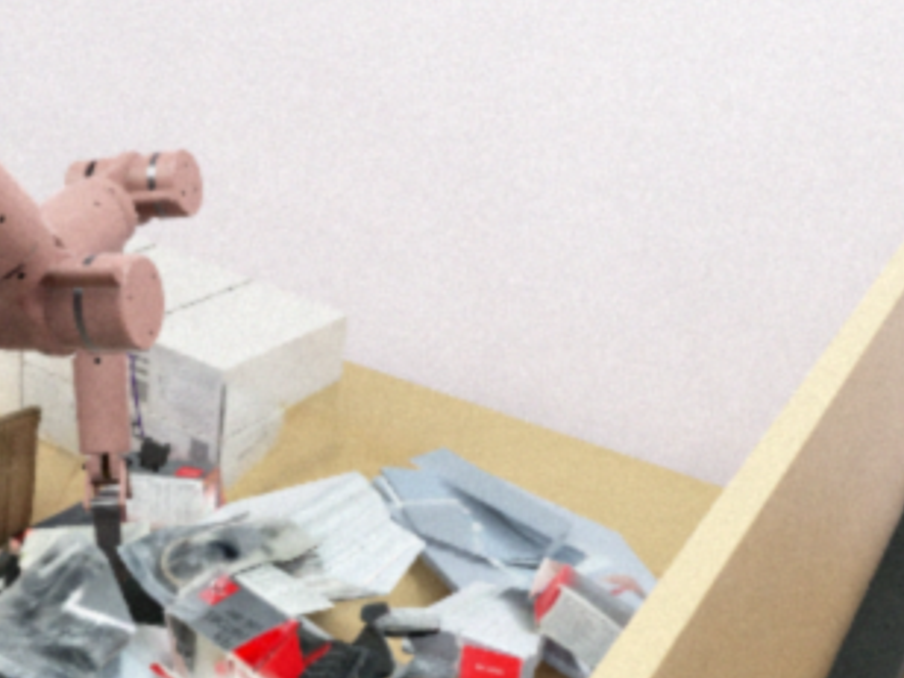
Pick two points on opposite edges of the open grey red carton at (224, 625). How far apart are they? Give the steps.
Actual size ≈ 10.7 cm
Edges: (184, 599), (298, 674)
Size in pixels = √((298 − 184)² + (674 − 599)²) = 136 px
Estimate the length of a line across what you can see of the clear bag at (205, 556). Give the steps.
Actual size ≈ 14.1 cm
Edges: (132, 574), (307, 533)
Size in pixels = √((307 − 132)² + (574 − 533)²) = 180 px
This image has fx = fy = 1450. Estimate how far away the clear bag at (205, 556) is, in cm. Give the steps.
Distance from the camera = focal length × actual size / size in pixels = 1450 × 14.1 / 180 = 113.6 cm
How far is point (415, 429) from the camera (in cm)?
165.3
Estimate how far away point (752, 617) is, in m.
0.667
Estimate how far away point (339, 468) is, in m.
1.556
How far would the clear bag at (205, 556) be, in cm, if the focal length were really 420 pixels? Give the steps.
Distance from the camera = focal length × actual size / size in pixels = 420 × 14.1 / 180 = 32.9 cm
